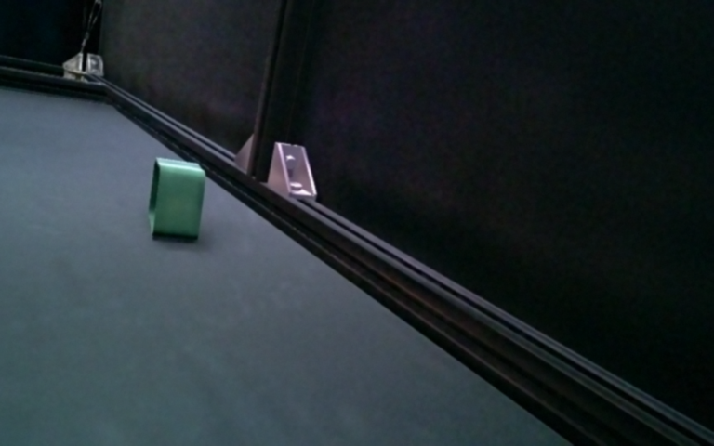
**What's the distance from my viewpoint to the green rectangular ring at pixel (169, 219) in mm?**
233 millimeters

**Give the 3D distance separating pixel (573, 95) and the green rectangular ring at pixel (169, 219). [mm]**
176 millimeters

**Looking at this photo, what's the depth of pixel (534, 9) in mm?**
195 millimeters

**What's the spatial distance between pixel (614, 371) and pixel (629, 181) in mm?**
64 millimeters

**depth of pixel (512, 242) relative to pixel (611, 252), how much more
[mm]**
30 millimeters

